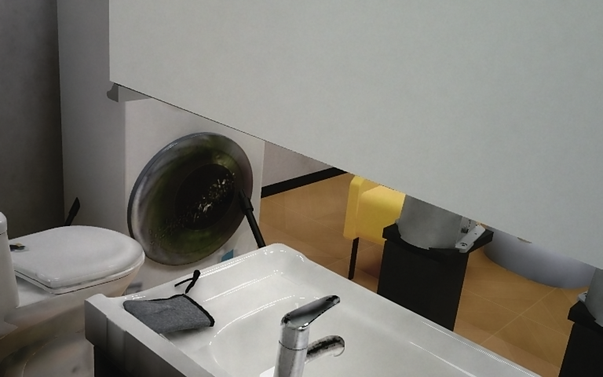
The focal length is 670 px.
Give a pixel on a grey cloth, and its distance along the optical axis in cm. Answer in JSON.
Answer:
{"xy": [163, 312], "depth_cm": 116.7}

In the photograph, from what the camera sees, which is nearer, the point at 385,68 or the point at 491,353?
the point at 385,68

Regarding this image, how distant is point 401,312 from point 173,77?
673 millimetres

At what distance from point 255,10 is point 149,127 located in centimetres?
167.4

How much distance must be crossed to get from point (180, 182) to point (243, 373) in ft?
4.29

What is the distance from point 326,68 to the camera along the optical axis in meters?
0.66

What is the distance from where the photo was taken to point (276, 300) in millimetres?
1323

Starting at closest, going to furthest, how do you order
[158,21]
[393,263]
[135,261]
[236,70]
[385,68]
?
[385,68]
[236,70]
[158,21]
[393,263]
[135,261]

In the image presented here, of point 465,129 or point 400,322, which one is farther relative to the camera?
point 400,322

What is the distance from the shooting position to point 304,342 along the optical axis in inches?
35.44

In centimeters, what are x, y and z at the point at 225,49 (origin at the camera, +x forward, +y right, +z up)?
(75.2, -8.5, 15.6)

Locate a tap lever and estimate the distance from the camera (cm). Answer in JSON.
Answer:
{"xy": [299, 323], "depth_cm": 89.8}

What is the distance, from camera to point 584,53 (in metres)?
0.49

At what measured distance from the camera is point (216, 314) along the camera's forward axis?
4.119ft

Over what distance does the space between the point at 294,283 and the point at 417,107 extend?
84.8 centimetres

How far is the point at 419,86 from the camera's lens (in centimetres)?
59.0

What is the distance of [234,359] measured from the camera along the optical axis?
1.22m

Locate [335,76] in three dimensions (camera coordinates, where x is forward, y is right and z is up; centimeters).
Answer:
(65.2, 3.3, 10.9)

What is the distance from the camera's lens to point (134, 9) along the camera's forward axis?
85.3 cm
